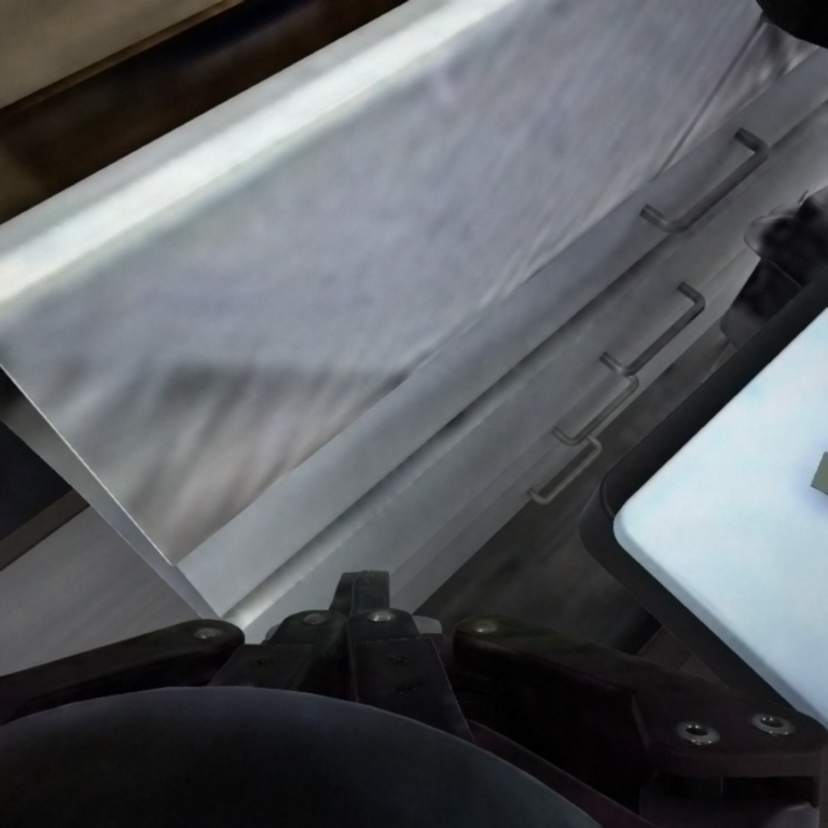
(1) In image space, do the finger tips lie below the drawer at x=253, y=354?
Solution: yes
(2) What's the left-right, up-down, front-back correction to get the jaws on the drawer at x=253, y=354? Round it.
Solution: 3 centimeters left, then 6 centimeters up, then 3 centimeters forward
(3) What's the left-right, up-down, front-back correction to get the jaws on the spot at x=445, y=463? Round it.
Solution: 3 centimeters right, then 0 centimeters up, then 27 centimeters forward
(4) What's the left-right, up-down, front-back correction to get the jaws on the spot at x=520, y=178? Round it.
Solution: 5 centimeters right, then 12 centimeters up, then 8 centimeters forward
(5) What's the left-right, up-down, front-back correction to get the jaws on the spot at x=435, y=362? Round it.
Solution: 2 centimeters right, then 6 centimeters up, then 19 centimeters forward
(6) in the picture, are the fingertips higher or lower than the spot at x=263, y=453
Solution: lower
